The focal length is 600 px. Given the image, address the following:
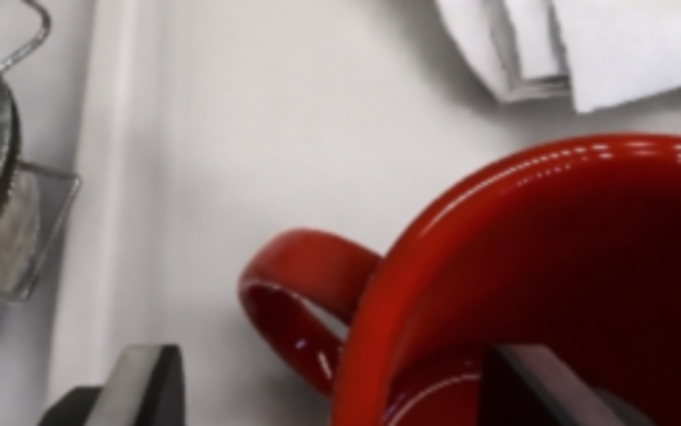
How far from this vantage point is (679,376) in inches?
5.01

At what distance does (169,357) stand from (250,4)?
16.5 cm

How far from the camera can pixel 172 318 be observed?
151mm

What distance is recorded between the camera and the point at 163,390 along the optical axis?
6.4cm

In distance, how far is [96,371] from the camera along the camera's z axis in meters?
0.119

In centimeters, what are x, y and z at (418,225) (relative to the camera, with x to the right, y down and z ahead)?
(0.9, 0.1, 7.8)

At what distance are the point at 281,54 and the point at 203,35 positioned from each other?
0.028 m

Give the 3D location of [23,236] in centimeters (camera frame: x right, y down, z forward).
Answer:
(-8.4, 0.6, 14.9)

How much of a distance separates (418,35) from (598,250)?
0.400 ft

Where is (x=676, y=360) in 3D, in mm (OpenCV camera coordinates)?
(63, 28, 125)

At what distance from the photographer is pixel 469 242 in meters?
0.084

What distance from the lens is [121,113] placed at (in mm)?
150

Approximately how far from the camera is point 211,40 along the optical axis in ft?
0.647

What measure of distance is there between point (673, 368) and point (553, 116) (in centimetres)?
9.2

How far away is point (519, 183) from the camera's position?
0.274 ft

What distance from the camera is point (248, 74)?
0.192 metres
